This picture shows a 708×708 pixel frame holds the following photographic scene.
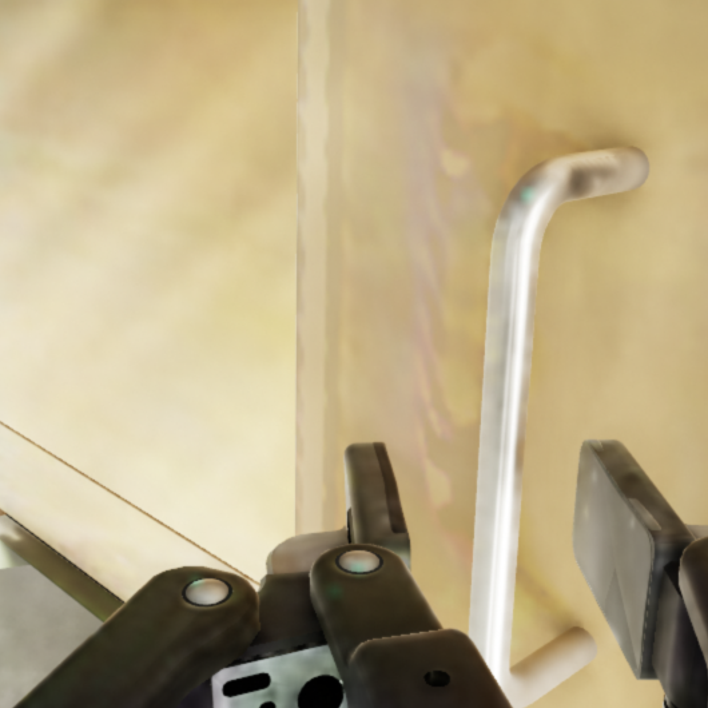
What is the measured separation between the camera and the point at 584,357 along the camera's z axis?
8.05 inches

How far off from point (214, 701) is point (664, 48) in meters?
0.13

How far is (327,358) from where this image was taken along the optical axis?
26.2 cm

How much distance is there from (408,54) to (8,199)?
53.1 centimetres

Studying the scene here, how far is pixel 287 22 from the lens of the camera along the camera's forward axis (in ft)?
1.50

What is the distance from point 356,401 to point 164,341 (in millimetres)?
345

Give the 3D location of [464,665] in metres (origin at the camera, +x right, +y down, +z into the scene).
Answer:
(0.010, 0.029, 0.096)

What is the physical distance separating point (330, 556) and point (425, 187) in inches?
4.73

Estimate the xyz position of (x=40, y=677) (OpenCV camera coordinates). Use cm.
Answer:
(-23.9, 24.8, 77.4)

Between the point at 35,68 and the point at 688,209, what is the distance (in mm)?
535

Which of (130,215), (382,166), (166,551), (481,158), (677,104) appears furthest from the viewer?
(166,551)

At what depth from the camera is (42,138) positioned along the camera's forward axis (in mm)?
639

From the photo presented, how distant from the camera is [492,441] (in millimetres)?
177

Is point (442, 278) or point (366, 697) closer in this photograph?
point (366, 697)

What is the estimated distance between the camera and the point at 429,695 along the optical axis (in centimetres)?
9.2

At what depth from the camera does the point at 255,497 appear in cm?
55.0

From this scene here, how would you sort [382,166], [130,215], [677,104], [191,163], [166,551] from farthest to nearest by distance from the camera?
[166,551] → [130,215] → [191,163] → [382,166] → [677,104]

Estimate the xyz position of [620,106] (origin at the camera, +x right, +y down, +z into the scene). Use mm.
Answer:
(49, -45, 188)

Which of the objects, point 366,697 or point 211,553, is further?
point 211,553

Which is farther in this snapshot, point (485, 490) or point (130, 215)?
point (130, 215)

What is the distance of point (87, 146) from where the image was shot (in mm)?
602

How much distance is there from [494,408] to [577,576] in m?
0.06

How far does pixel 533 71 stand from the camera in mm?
200
